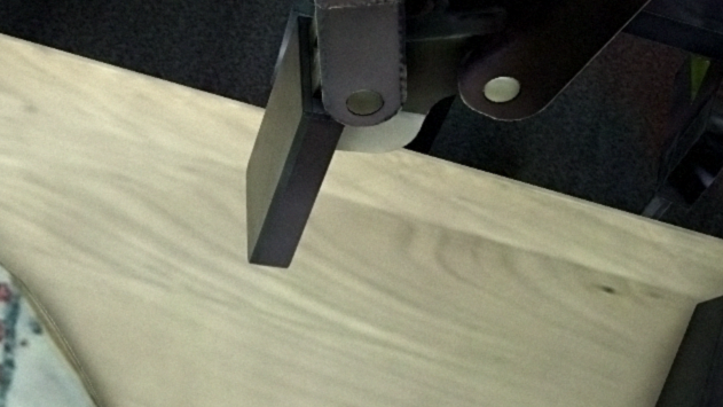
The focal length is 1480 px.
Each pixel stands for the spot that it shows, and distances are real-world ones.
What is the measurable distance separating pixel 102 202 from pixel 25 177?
0.022 metres

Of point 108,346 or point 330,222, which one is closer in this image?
point 108,346

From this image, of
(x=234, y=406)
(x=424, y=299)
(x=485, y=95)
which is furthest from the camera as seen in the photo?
(x=424, y=299)

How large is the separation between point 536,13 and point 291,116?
0.042 m

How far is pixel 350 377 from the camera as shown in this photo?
1.328 ft

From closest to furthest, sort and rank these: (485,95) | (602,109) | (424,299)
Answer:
1. (485,95)
2. (424,299)
3. (602,109)

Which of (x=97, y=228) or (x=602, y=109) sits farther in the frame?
(x=602, y=109)

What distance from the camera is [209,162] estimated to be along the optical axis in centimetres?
42.7

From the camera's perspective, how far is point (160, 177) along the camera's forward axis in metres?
0.421

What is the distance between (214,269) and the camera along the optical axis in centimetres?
41.1

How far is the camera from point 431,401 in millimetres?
407

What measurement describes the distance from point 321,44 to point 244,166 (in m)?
0.230

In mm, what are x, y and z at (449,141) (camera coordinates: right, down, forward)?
(91, -64, 1526)

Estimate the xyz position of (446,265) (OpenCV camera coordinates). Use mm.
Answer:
(24, 18, 428)

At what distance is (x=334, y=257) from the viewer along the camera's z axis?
42.1 centimetres

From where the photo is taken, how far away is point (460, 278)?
427mm

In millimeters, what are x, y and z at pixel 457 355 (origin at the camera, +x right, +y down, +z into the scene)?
(27, 42, 415)

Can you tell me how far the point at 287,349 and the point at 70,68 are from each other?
0.106 metres

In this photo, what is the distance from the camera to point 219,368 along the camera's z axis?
1.304ft

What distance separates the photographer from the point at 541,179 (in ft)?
5.015

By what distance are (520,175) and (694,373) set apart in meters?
1.116

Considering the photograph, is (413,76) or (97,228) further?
(97,228)

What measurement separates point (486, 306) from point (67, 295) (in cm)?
11.8
